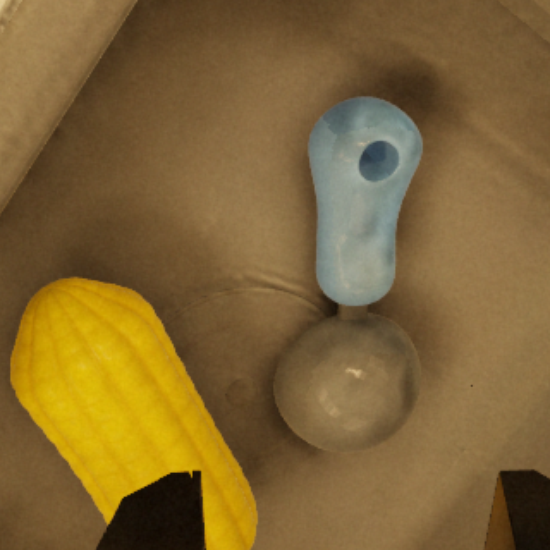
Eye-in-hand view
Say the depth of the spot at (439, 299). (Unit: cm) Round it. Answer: Estimated at 23 cm.
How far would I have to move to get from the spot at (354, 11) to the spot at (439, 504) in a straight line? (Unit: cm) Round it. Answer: About 13 cm apart.
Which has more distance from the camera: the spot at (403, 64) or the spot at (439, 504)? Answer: The spot at (439, 504) is deeper.
